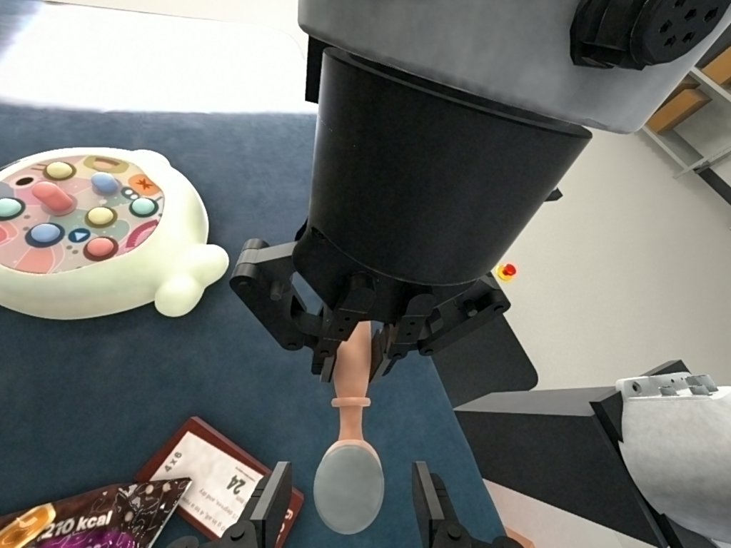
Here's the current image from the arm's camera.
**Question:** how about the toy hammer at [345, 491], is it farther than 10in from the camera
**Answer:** Nope

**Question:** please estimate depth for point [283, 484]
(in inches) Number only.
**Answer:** 5.1

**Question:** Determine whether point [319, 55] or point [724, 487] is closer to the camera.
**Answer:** point [319, 55]

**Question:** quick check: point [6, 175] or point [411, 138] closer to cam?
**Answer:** point [411, 138]

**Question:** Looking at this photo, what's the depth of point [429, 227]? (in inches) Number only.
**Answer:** 2.5

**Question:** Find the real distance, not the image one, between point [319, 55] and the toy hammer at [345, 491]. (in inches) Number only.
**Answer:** 7.4

